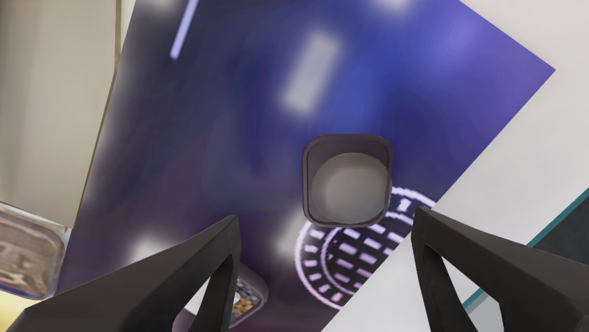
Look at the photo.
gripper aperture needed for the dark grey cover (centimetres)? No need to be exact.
4 centimetres

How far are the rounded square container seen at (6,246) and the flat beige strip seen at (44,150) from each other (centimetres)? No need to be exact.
6 centimetres

